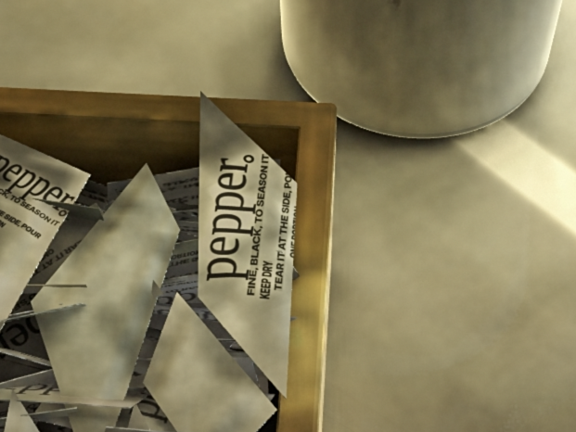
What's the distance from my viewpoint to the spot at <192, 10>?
~0.482 m.
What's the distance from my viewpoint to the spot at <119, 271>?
~0.335 m.
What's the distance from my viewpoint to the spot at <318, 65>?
~0.445 m.
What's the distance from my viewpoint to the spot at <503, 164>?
~0.448 m.
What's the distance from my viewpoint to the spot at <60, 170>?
~0.351 m.
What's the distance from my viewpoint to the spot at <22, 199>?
~0.346 m.
